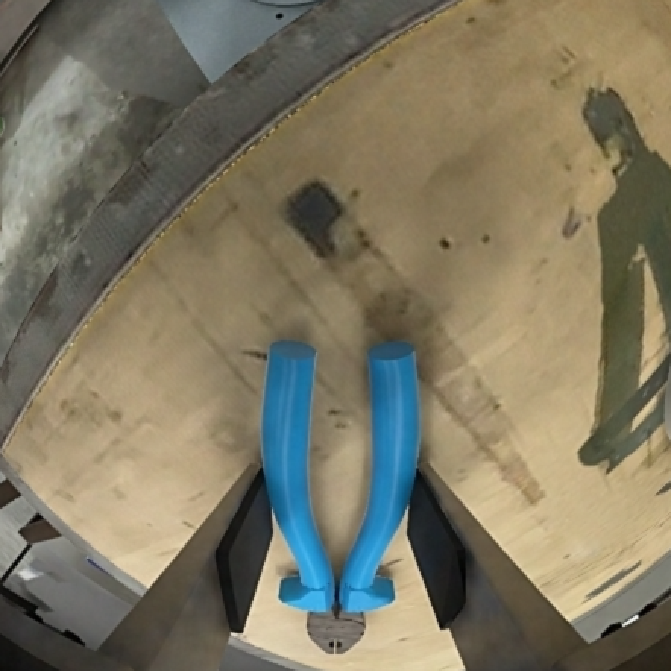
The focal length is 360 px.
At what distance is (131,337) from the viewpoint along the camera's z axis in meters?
0.10

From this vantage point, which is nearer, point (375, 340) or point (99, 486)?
point (375, 340)

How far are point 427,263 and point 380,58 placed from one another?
0.195 ft

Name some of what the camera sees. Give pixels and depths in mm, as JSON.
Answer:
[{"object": "blue handled pliers", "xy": [277, 419], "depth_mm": 94}]

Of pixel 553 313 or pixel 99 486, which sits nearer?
pixel 553 313

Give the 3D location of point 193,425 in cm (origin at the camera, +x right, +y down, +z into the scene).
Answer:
(-4.9, 3.2, 11.4)

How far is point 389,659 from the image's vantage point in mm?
192

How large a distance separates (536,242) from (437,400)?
0.06 meters

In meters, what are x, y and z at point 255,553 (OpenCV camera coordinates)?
(-0.022, 0.063, 0.087)

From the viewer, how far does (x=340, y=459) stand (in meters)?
0.12

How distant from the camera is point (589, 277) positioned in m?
0.09

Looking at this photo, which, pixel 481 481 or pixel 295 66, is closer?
pixel 295 66

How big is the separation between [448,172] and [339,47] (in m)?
0.05

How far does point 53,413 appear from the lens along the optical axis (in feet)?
0.39

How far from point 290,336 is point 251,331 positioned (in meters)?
0.01

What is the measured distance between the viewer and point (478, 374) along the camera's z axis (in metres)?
0.10

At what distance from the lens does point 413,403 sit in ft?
0.31

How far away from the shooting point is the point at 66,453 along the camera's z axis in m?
0.12
